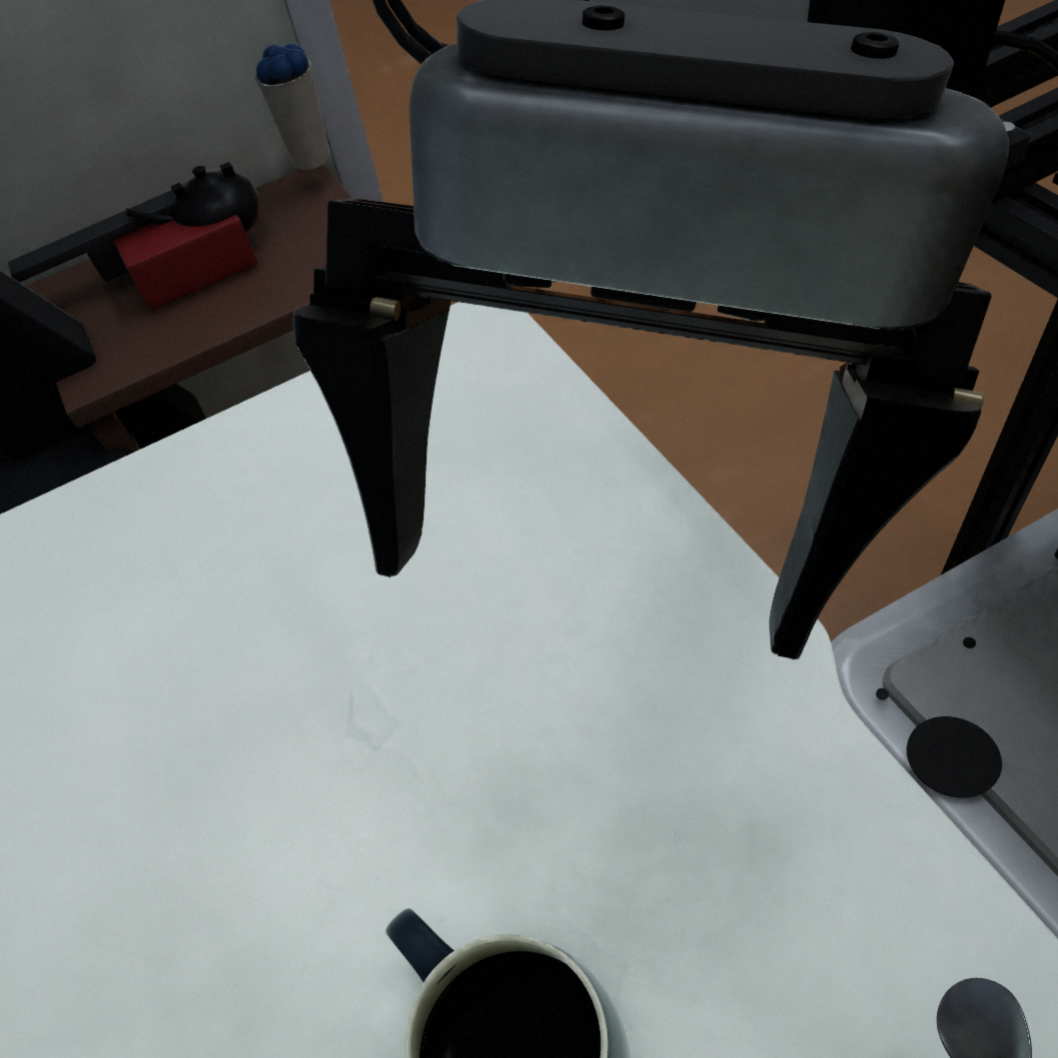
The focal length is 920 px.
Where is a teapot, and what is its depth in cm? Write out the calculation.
Position in the image: (191, 209)
Edges: (190, 226), (197, 166)
Apparent span = √((197 - 190)² + (226 - 166)²) = 60 px
Physical span ≈ 6.8 cm
Depth = focal length · physical span / apparent span = 920 · 6.8 / 60 = 104.3 cm
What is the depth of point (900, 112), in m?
0.111
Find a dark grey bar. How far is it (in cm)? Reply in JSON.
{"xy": [106, 229], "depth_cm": 105.9}
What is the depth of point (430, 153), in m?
0.127
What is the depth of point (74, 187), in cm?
112.7
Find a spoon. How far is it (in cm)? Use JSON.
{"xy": [975, 1030], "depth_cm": 29.2}
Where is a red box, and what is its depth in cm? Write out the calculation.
Position in the image: (178, 249)
Edges: (131, 276), (242, 227)
Apparent span = √((242 - 131)² + (276 - 227)²) = 121 px
Physical span ≈ 13.9 cm
Depth = focal length · physical span / apparent span = 920 · 13.9 / 121 = 105.7 cm
